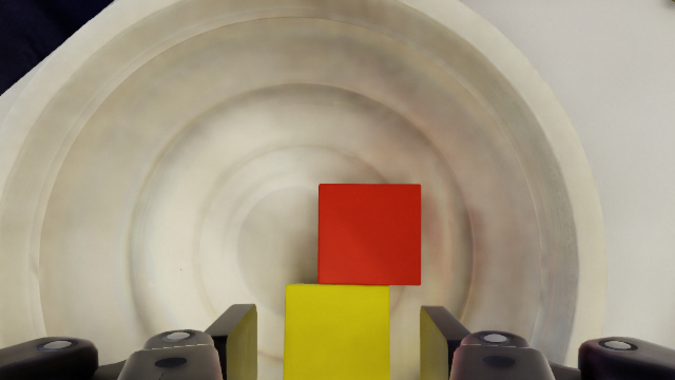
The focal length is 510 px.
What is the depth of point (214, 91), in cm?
15.7
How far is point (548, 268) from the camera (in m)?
0.130
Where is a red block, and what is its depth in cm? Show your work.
Position in the image: (353, 229)
Opposite edges: (318, 234), (420, 234)
Size in the image = 420 - 318 = 102 px
Physical size ≈ 2.9 cm
Distance = focal length * physical size / size in the image = 510 * 2.9 / 102 = 14.5 cm
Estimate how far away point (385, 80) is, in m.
0.154
